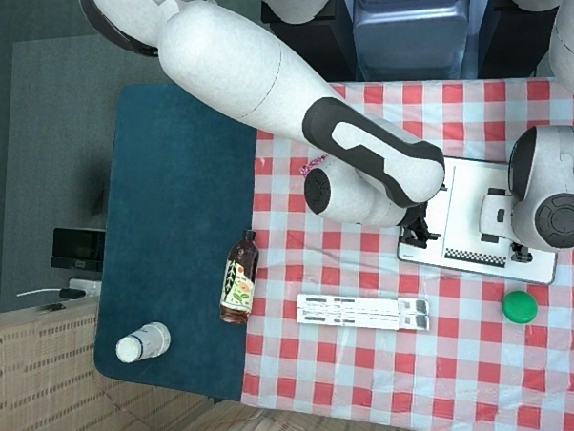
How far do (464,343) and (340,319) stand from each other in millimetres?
253

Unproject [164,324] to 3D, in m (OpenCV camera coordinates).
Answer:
(-0.287, 0.256, 1.145)

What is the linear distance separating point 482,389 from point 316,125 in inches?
27.44

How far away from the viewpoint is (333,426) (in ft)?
3.999

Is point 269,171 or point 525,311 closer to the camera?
point 525,311

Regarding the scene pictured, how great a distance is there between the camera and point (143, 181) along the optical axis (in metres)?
1.169

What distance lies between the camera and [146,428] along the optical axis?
147.0cm

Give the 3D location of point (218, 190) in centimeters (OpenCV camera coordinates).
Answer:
(-15.8, -5.9, 111.4)

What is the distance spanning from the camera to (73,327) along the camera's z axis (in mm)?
1215

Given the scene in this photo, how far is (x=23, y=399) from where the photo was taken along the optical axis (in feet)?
3.472

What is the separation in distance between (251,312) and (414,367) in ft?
1.211

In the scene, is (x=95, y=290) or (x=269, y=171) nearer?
(x=269, y=171)

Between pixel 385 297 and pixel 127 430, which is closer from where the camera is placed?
pixel 385 297

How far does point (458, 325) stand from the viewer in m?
0.963

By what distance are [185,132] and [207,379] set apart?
1.894 feet

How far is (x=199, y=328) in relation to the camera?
112.0cm

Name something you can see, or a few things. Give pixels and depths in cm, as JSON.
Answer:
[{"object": "dark drink bottle", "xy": [241, 296], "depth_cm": 102.8}, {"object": "white folding stand", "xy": [308, 314], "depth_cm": 103.5}, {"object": "green ball", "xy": [527, 308], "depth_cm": 87.2}, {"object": "white cup", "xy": [155, 339], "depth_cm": 109.2}]

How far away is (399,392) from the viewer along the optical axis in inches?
39.09
